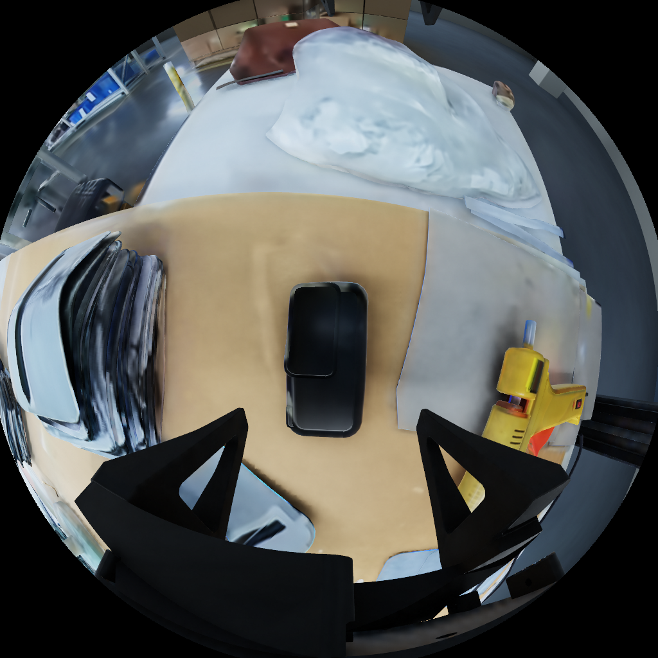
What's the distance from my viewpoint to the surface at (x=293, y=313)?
154mm.
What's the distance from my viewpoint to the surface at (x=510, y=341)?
175mm.
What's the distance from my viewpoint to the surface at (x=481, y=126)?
219mm.
